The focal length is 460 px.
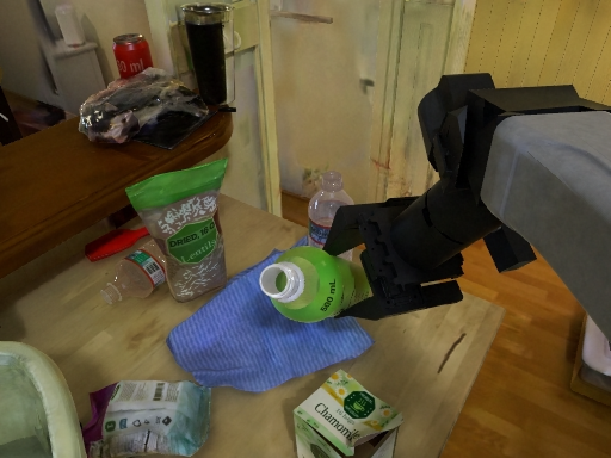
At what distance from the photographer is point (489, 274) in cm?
200.2

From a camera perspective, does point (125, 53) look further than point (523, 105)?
Yes

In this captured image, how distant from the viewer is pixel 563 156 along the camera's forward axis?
20.8cm

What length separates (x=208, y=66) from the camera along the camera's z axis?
0.851 metres

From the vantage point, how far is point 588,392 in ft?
4.956

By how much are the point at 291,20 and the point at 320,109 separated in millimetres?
393

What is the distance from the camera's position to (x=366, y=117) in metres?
2.007

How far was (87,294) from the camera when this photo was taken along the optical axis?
0.717 meters

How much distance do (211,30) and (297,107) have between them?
1418 mm

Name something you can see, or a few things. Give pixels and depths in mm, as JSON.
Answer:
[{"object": "black tumbler", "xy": [209, 47], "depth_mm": 827}, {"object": "clear bottle", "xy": [148, 262], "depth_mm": 686}]

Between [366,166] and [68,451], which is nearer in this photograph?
[68,451]

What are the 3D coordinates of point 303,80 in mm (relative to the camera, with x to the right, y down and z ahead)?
(-8, -677, 2098)

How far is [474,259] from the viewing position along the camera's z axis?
6.838 ft

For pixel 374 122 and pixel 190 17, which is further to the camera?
pixel 374 122

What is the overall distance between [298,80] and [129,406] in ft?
6.030

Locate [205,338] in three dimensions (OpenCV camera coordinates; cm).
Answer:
(-13.4, 14.7, 61.8)

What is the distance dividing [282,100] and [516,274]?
1.336 meters

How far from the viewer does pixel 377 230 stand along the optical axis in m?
0.412
